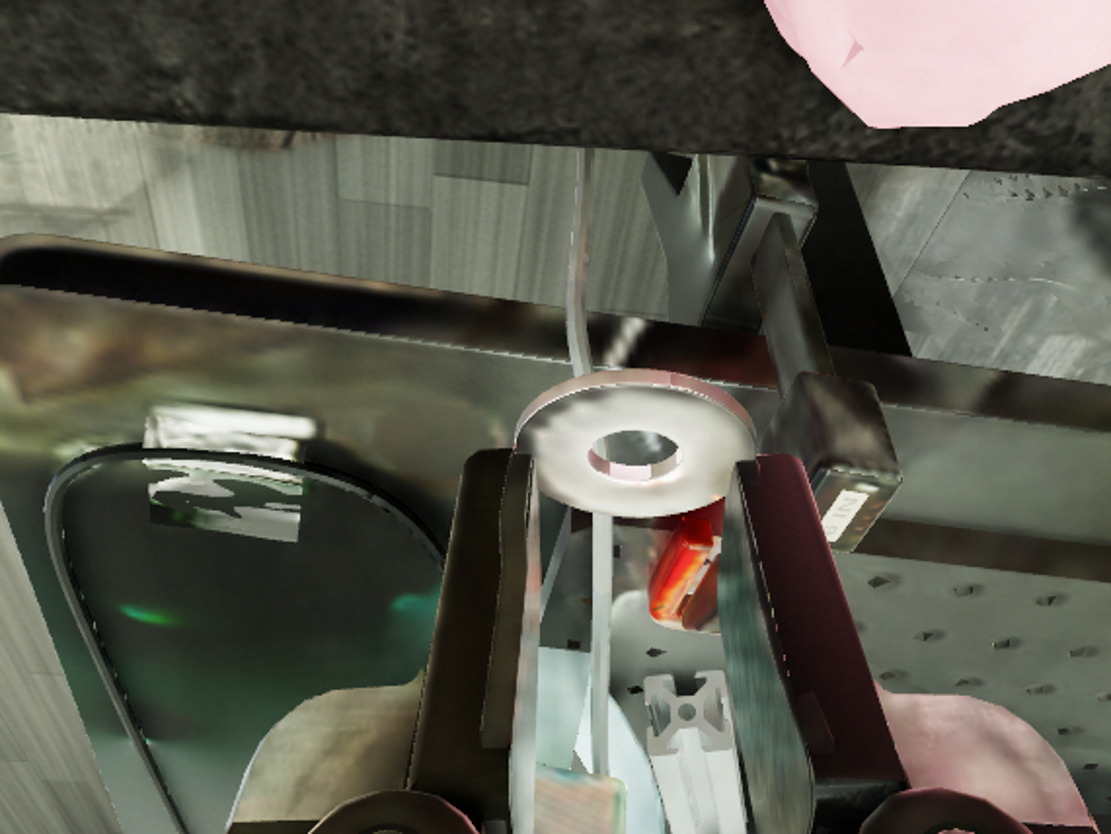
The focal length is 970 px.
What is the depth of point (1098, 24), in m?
0.115
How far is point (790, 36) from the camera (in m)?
0.173
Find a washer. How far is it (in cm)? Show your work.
Pixel: (698, 460)
Edges: (514, 442), (755, 442)
Size in pixels = 755 - 514 = 241 px
True size ≈ 2.2 cm
Depth = focal length · true size / size in pixels = 970 · 2.2 / 241 = 8.9 cm
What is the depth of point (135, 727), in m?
0.354
